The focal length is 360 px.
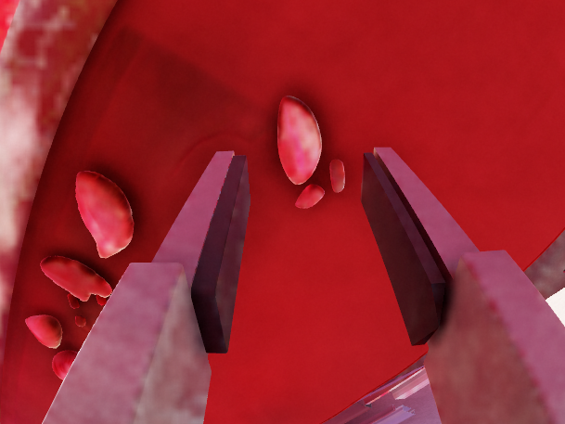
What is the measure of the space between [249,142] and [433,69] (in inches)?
2.63

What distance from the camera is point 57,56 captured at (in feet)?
0.27

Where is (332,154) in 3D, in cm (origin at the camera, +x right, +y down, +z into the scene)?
(1.7, -2.0, 12.1)

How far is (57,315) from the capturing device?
0.546 ft

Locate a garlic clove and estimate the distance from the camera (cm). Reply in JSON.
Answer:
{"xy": [301, 154], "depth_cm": 10.8}

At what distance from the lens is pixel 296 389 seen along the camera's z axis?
0.630 ft

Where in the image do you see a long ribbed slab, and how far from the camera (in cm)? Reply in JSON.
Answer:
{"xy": [30, 75], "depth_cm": 7.4}

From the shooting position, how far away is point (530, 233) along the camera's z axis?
138 mm

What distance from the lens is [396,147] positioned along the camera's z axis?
4.71 inches

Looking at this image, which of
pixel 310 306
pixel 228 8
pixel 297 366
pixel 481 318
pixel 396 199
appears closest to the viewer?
pixel 481 318

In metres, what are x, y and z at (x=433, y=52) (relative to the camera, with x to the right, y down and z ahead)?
(0.049, -0.052, 0.103)

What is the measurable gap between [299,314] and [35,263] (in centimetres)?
13.1

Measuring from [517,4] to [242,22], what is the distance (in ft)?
0.31

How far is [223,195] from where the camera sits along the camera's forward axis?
2.47 inches

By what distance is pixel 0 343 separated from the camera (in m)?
0.17

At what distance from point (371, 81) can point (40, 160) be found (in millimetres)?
122

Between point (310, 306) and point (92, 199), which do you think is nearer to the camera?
point (92, 199)

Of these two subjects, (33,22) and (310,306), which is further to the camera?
(310,306)

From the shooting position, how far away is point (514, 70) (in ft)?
0.34
